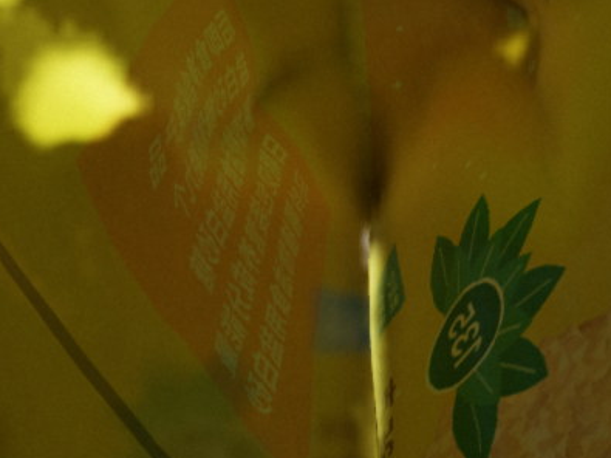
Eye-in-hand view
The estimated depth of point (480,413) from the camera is fourteen centimetres.
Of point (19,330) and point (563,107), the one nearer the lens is point (19,330).
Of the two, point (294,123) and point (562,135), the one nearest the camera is point (562,135).
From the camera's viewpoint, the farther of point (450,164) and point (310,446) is point (450,164).
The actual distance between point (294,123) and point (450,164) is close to three centimetres.
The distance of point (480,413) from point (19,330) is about five centimetres.
